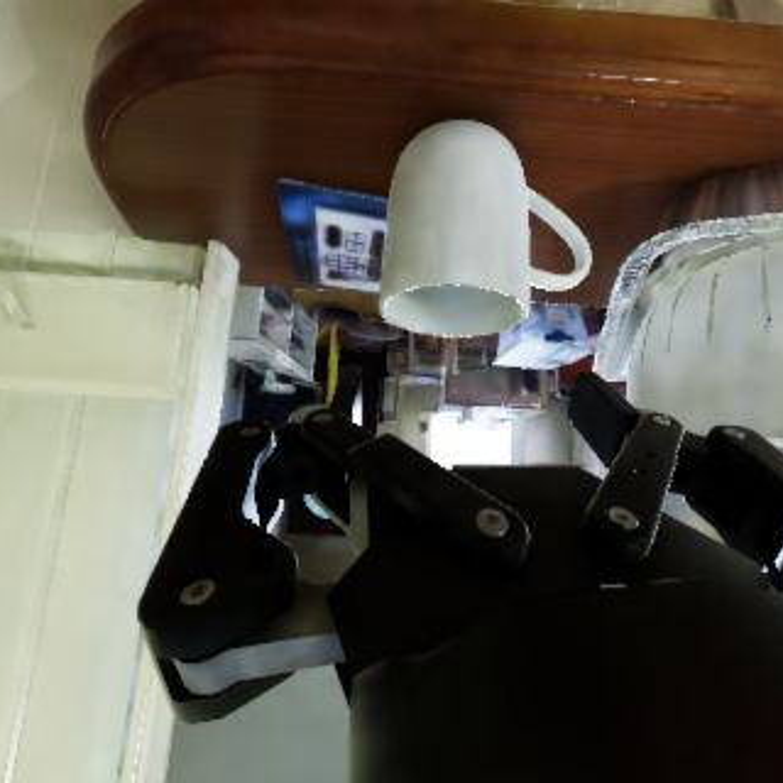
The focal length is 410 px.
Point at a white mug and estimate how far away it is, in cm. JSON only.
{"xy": [458, 253], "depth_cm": 18.9}
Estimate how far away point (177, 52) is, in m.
0.19
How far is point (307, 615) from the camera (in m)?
0.07
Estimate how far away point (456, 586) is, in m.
0.07
